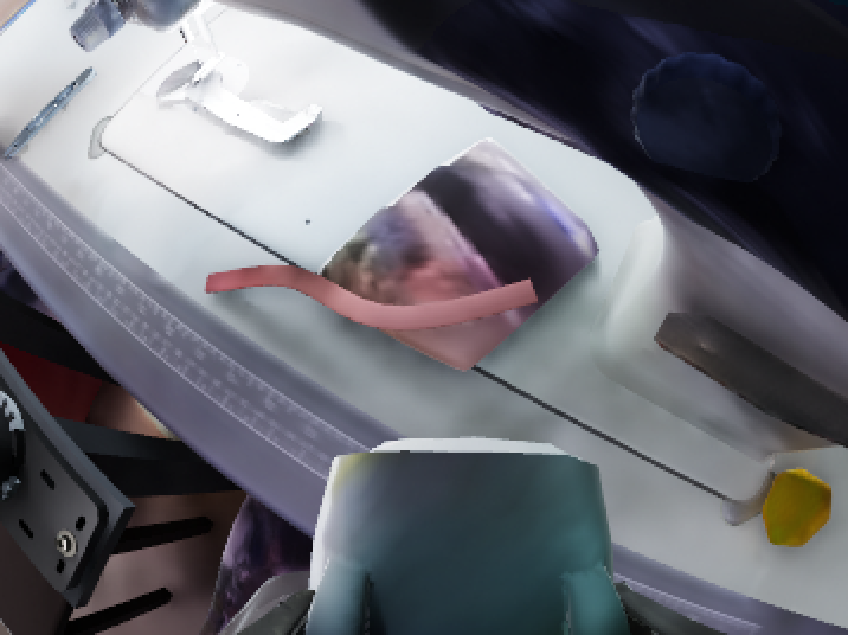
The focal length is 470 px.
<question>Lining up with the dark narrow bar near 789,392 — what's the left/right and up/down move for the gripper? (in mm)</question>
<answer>right 116 mm, then up 24 mm</answer>
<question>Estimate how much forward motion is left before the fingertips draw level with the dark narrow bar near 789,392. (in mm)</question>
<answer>52 mm</answer>
